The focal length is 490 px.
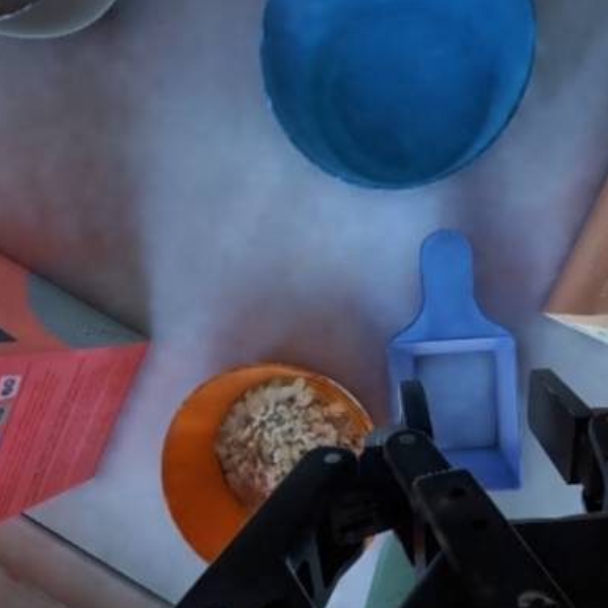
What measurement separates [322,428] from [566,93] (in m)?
0.21

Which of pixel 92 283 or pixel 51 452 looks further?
pixel 92 283

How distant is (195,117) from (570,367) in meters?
0.25

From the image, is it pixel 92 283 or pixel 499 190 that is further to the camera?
pixel 92 283

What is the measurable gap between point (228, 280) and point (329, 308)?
0.205ft

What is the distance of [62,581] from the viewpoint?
33.2 centimetres

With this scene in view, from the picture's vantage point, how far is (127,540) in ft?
1.05

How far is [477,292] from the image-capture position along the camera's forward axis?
25.9cm

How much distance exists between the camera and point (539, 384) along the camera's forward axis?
0.14 metres

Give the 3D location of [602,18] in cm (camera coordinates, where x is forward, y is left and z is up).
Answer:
(24.7, -15.0, 14.1)

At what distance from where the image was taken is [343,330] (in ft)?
0.92

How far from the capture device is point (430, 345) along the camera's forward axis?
240mm

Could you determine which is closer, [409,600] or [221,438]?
[409,600]

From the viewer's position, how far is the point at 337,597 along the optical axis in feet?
0.92

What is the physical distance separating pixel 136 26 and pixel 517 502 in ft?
1.13

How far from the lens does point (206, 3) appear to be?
0.30 metres

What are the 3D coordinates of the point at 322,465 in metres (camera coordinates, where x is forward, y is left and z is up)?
(0.108, -0.005, -0.037)

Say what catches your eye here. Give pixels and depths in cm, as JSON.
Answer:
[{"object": "blue bowl", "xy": [378, 68], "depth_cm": 27.3}, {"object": "blue scoop", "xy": [449, 259], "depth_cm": 22.8}, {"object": "orange bowl", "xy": [193, 430], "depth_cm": 27.0}]
